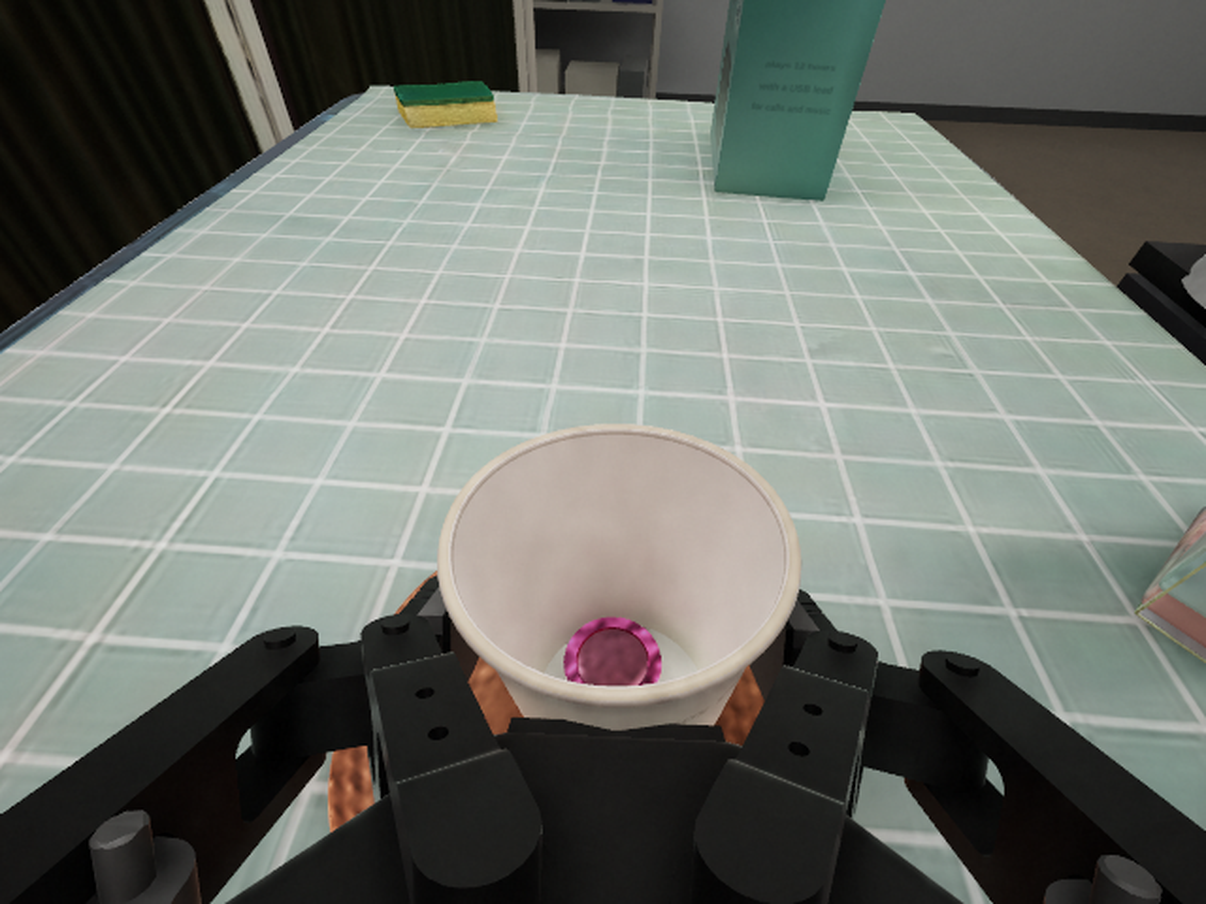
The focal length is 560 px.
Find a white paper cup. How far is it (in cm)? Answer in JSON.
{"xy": [537, 552], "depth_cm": 15.4}
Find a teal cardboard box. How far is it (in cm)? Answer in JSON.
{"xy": [784, 115], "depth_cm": 45.2}
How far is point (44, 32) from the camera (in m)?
0.653
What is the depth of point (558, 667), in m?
0.174
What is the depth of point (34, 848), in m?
0.058
